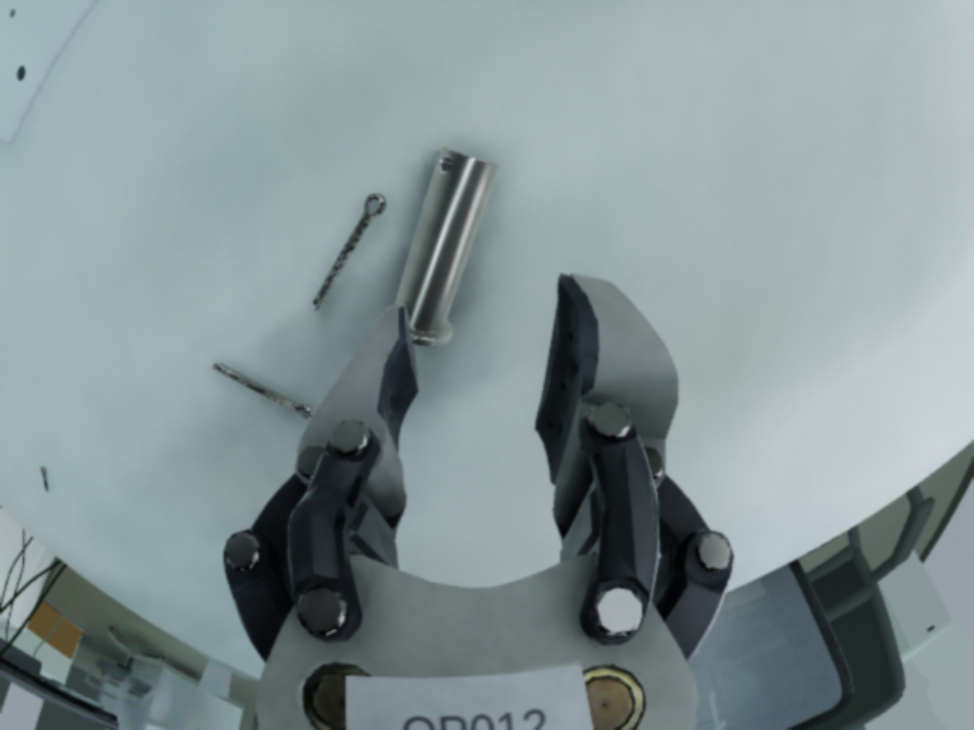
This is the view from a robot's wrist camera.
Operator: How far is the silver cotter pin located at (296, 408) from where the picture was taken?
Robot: 19.6 cm
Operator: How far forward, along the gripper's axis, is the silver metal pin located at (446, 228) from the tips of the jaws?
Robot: 2.6 cm
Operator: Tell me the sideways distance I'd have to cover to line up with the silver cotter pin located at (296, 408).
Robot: 8.6 cm left
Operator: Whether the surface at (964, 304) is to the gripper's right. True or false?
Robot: True
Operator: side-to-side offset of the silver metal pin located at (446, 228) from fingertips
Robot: 1.0 cm left
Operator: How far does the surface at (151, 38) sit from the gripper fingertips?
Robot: 16.5 cm
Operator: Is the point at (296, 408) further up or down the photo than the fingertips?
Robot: Down
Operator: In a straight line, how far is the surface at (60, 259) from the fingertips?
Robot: 21.3 cm
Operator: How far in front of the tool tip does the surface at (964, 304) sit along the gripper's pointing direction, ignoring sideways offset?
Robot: 4.7 cm
